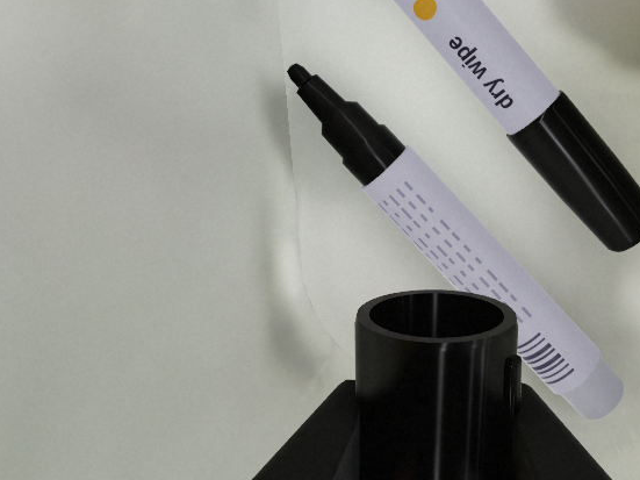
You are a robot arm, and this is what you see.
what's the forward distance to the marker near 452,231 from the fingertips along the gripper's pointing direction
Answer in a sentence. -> The fingertips would draw even with the marker near 452,231 after a forward move of 0.109 meters.
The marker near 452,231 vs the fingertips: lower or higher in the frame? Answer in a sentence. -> In the frame, the marker near 452,231 appears higher than the fingertips.
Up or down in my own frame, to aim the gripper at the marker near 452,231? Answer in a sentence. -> To aim directly at the marker near 452,231, the end effector must shift, in its own frame, down.
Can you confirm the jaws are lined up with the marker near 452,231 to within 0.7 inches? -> No
